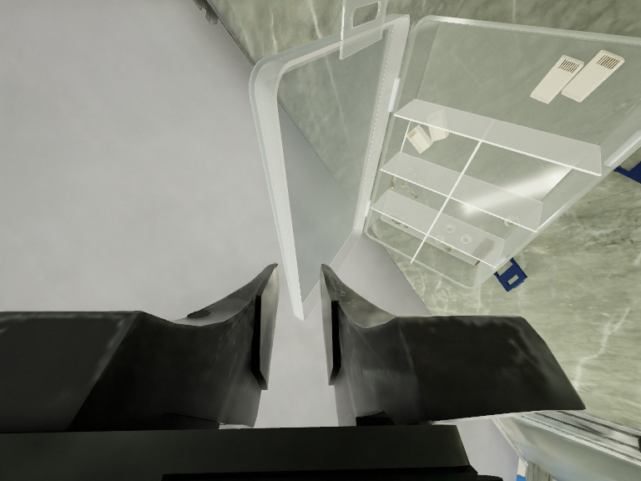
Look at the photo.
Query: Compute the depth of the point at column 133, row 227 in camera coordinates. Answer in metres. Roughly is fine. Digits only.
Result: 0.22
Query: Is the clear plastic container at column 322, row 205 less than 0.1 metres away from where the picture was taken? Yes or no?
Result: no
